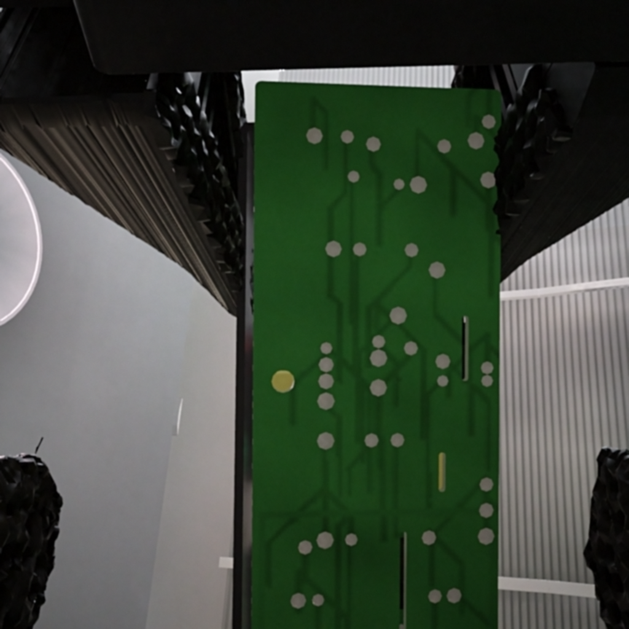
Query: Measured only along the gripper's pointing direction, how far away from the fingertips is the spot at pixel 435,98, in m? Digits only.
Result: 0.025
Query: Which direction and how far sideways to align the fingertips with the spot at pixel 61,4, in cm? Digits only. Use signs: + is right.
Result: -3.0
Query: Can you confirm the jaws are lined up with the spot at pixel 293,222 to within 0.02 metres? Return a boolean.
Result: false
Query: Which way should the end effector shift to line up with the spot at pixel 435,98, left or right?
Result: right
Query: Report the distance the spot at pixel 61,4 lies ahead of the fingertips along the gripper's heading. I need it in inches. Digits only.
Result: 0.4
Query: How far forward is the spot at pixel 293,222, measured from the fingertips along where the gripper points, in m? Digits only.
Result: 0.013
